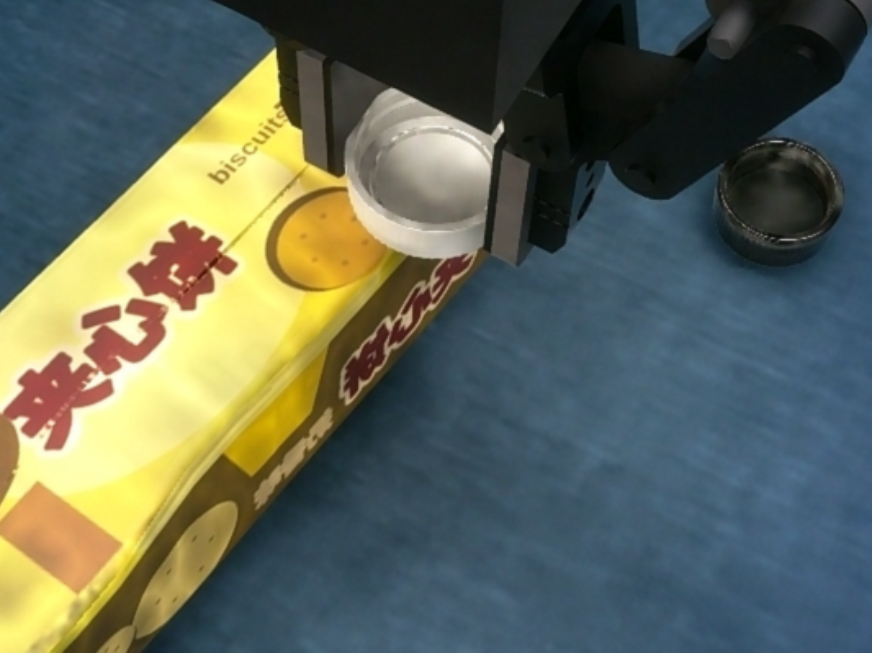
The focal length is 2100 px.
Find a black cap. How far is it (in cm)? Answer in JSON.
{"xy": [779, 208], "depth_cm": 46.1}
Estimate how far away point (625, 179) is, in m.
0.325
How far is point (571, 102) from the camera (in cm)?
32.2
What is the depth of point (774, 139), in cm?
45.9
